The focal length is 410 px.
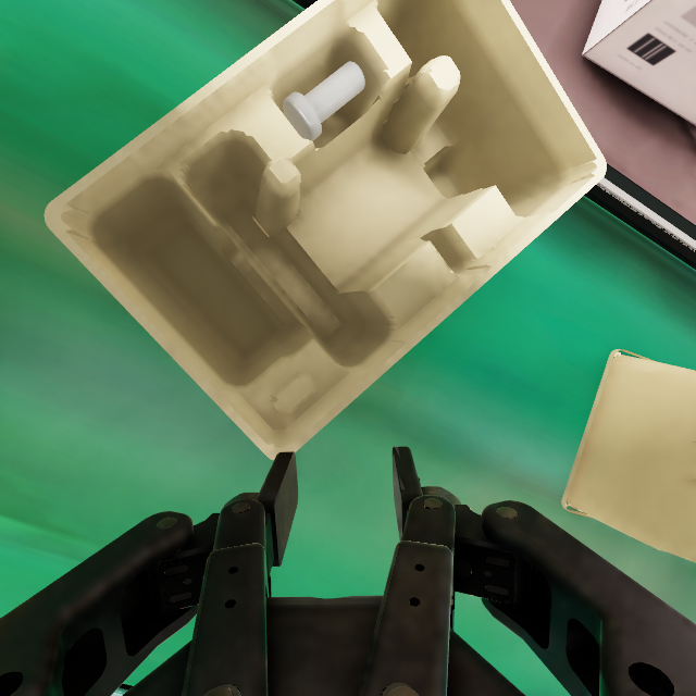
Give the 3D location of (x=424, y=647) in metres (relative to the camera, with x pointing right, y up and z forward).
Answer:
(0.012, -0.047, 0.065)

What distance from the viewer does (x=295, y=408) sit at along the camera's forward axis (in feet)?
0.652

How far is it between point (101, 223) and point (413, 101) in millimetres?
165

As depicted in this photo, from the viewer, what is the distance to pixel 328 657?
71 millimetres

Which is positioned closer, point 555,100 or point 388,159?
point 555,100

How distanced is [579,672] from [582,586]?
0.76 inches

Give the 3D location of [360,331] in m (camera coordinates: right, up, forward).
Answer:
(0.008, 0.011, 0.259)

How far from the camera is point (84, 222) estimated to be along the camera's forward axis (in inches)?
6.88

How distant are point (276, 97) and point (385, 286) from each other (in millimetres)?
108

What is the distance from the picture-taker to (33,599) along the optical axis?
0.084 metres

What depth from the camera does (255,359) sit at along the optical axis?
248 millimetres

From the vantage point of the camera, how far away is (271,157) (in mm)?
188

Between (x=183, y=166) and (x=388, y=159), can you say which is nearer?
(x=183, y=166)

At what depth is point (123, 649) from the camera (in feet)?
0.305

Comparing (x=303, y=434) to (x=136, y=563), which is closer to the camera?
(x=136, y=563)

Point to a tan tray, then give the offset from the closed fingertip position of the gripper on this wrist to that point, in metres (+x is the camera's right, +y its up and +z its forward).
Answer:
(320, 235), offset (-0.016, 0.118, 0.096)

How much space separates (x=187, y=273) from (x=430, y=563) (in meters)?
0.227

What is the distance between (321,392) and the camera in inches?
7.95
